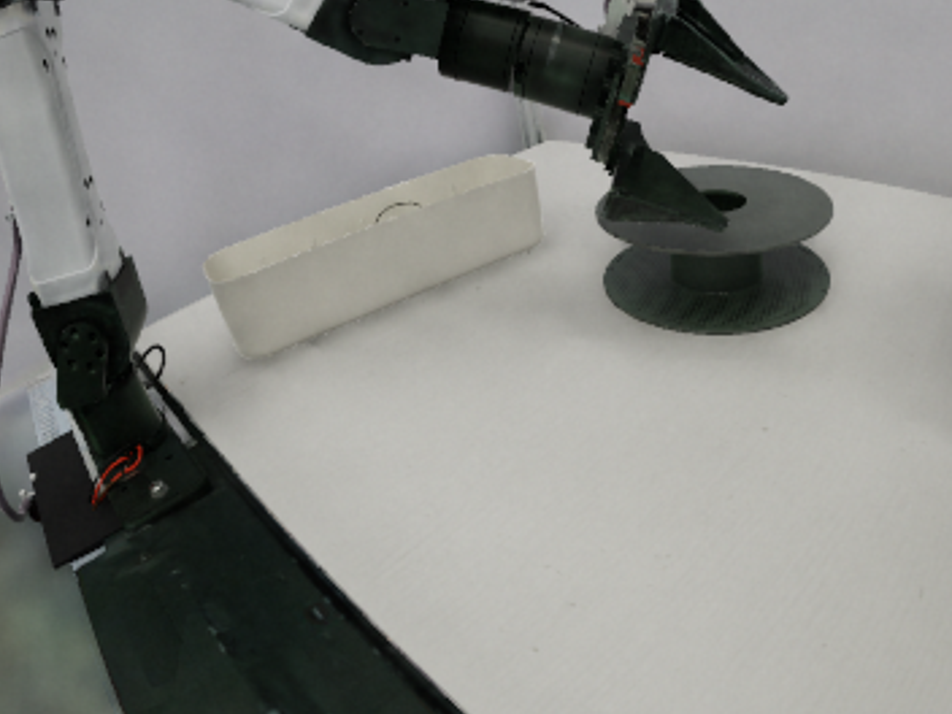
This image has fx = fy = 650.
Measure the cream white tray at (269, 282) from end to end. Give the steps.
True size ~ 32.0 cm
Endpoints: (221, 312), (537, 186)
Apparent size = sqrt((537 - 221)**2 + (312 - 186)**2) = 340 px
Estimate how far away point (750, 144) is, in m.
0.77
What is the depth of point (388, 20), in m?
0.34
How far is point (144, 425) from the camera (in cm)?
45.6
